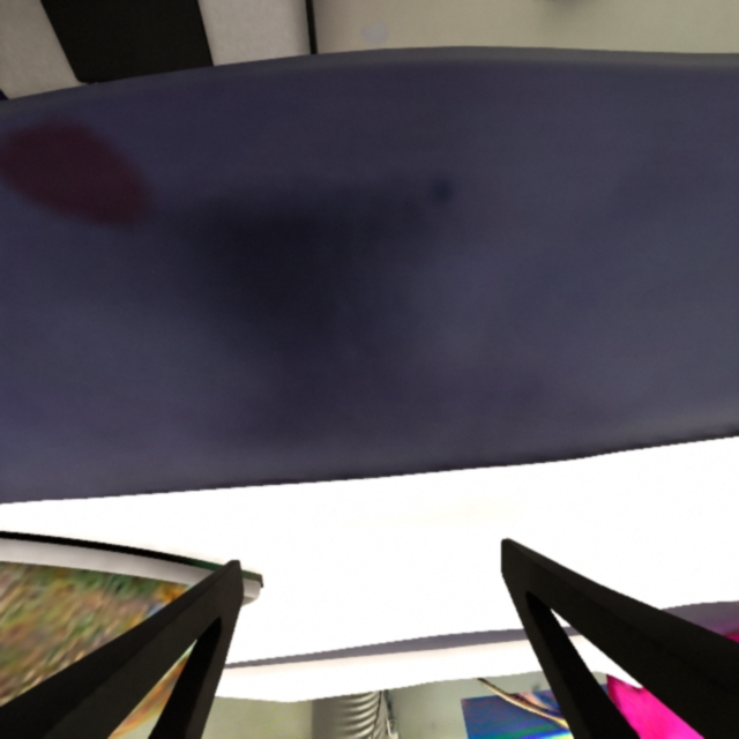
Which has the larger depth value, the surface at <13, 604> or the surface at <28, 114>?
surface at <13, 604>
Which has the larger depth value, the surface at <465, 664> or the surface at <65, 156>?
surface at <465, 664>
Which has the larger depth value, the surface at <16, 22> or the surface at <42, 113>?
surface at <16, 22>
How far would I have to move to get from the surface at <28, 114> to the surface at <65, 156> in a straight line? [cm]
0.9
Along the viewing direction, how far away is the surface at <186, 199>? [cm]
4.1
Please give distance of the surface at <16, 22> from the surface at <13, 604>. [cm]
70.9
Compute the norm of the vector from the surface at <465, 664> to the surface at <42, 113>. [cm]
50.0
